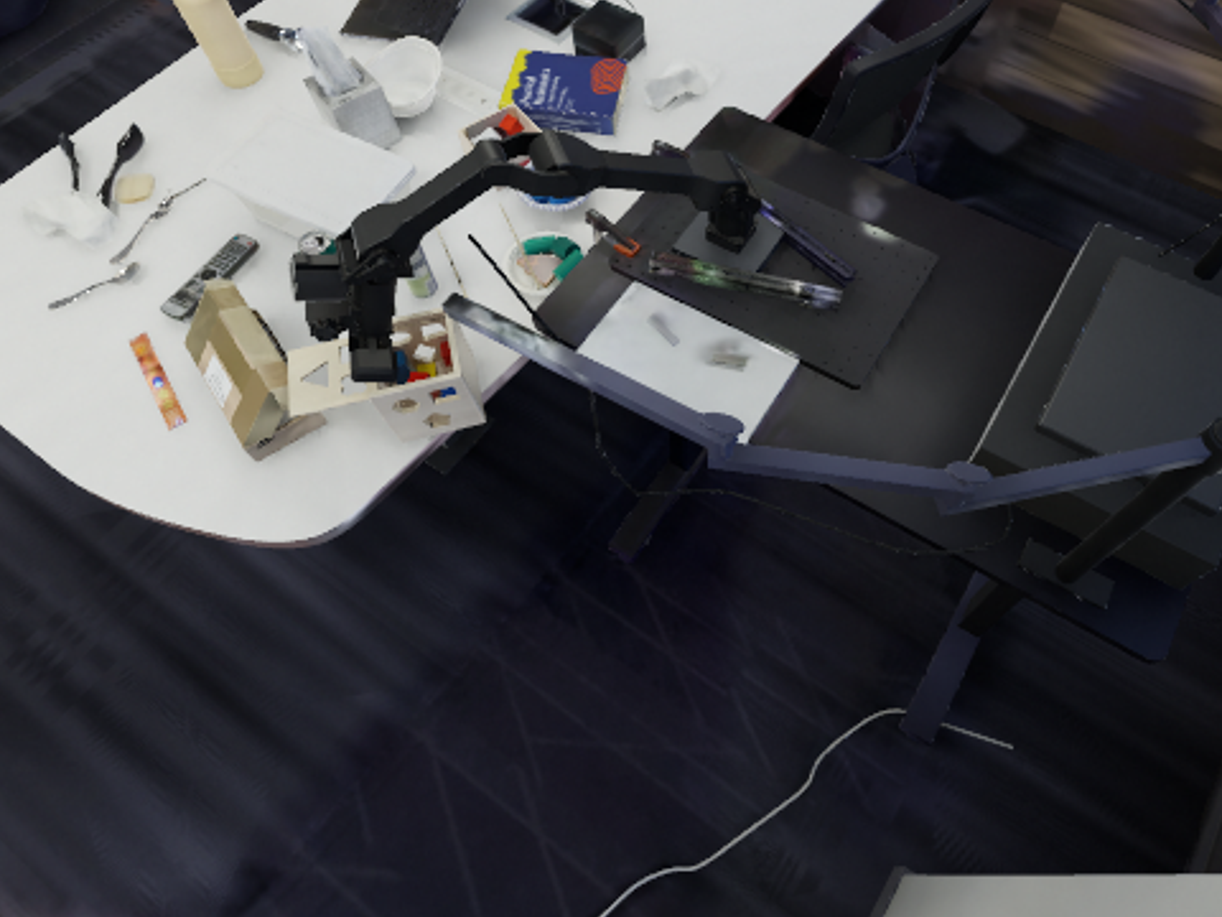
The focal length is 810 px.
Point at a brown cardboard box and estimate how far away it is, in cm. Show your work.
Location: (227, 340)
Edges: (201, 297), (290, 442)
Span in pixels = √((290 − 201)² + (442 − 297)²) = 170 px
Real span ≈ 27.8 cm
Depth = focal length × real span ÷ span in pixels = 810 × 27.8 ÷ 170 = 132.5 cm
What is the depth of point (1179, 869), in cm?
171.8
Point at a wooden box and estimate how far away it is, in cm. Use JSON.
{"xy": [428, 419], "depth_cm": 133.6}
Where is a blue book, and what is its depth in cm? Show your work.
Location: (558, 92)
Edges: (504, 85), (623, 98)
Span in pixels = √((623 − 504)² + (98 − 85)²) = 120 px
Real span ≈ 25.0 cm
Depth = focal length × real span ÷ span in pixels = 810 × 25.0 ÷ 120 = 168.8 cm
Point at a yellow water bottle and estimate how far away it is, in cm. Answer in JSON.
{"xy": [230, 64], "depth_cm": 168.7}
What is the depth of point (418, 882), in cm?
168.5
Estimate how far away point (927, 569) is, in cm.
203.0
